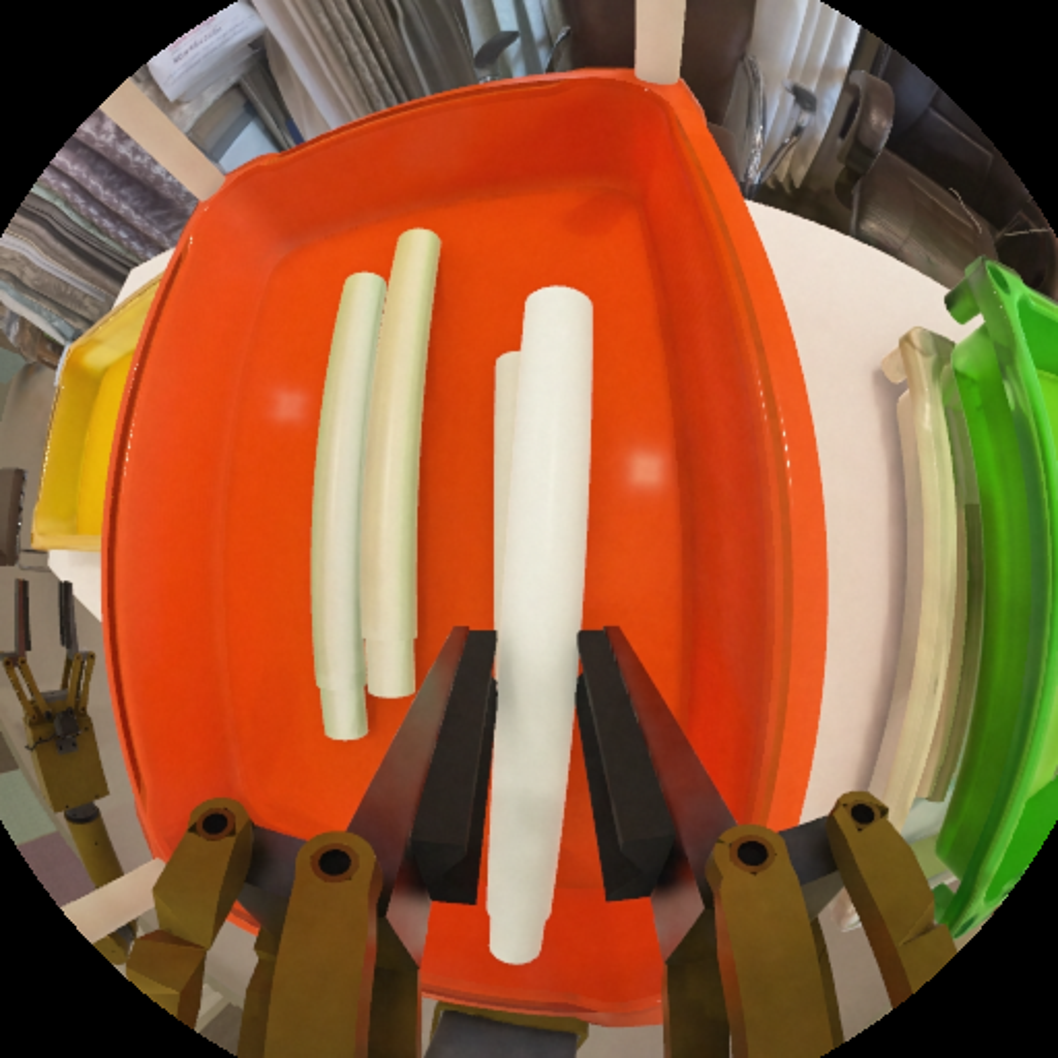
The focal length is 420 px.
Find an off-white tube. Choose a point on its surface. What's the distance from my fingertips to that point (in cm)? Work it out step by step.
Where the fingertips would meet: at (536, 664), depth ≈ 11.0 cm
Off-white tube: at (385, 476), depth ≈ 16.2 cm
Ahead = object depth - fingertip depth = 16.2 - 11.0 = 5.2 cm
Right of the fingertips ≈ -6.1 cm
Down from the fingertips ≈ -5.9 cm
Distance = √(ahead² + right² + down²) = √(5.2² + (-6.1)² + (-5.9)²) = 10.0 cm
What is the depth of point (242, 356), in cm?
21.1
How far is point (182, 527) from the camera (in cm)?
17.4
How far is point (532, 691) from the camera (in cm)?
10.0
